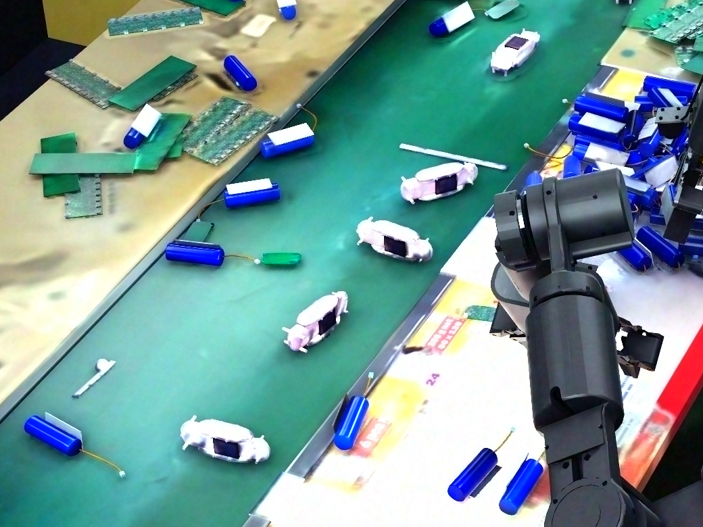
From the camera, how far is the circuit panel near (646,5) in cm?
275
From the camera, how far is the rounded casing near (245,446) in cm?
206
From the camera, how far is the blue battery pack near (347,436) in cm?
207
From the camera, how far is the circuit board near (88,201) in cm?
245
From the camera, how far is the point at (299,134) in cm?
251
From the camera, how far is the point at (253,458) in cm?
207
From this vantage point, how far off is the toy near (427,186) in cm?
241
